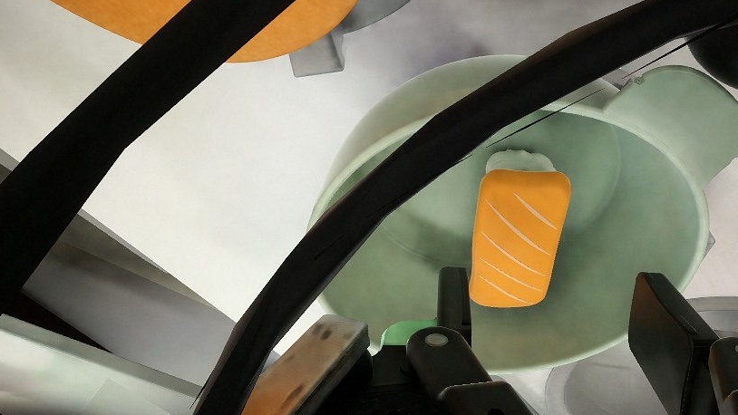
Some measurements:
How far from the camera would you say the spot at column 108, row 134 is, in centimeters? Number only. 3.9
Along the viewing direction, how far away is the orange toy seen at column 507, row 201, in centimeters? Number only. 18.9
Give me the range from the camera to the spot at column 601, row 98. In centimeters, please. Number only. 15.5
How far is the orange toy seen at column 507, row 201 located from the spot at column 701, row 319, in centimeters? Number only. 6.9
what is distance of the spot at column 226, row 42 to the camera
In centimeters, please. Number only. 4.2
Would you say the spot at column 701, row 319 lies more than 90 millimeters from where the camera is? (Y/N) Y
